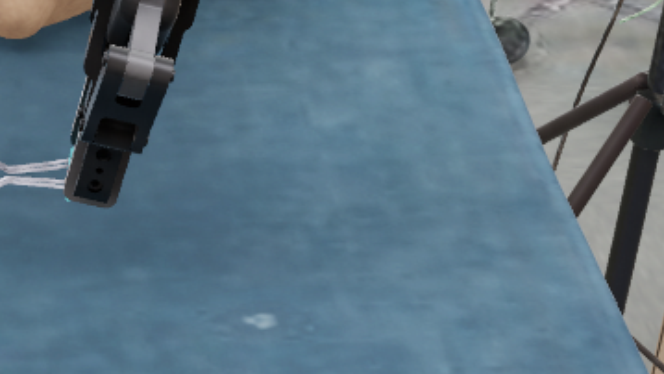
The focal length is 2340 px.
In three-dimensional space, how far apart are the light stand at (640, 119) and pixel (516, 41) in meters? 0.69
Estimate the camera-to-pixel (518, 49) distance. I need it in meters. 2.57
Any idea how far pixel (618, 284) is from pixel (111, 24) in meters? 1.19
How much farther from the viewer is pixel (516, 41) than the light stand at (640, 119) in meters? 0.68
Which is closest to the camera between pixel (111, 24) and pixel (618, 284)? pixel (111, 24)
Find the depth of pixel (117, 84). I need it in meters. 0.86
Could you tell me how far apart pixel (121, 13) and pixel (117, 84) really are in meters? 0.03
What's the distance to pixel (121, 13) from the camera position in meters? 0.87
